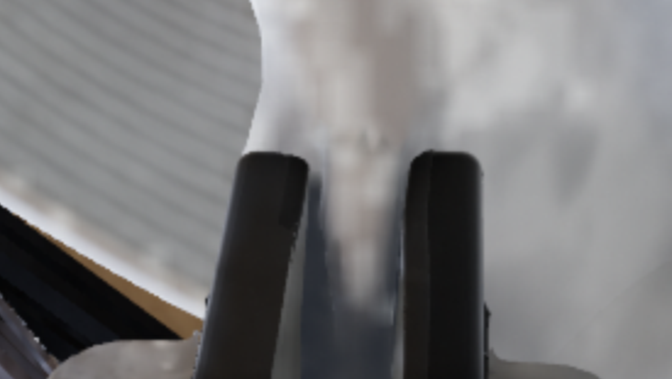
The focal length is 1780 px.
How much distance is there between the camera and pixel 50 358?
669 mm

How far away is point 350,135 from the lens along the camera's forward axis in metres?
0.17

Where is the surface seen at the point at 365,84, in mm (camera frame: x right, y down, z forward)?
(3, -10, 166)

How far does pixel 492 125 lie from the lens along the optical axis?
179 mm

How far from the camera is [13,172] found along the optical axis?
37.8 centimetres

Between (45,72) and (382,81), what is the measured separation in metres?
0.25

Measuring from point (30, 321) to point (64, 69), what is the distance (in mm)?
283

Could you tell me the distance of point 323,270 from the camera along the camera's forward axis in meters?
0.17

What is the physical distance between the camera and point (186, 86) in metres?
0.44

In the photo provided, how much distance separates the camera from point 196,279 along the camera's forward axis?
0.39m

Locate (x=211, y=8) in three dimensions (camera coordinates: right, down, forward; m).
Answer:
(-0.033, -0.048, 0.474)

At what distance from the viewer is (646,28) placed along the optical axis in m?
0.19

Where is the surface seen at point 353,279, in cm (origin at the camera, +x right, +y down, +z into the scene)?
(0.2, 0.8, 16.2)

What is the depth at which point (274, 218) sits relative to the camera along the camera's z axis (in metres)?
0.16
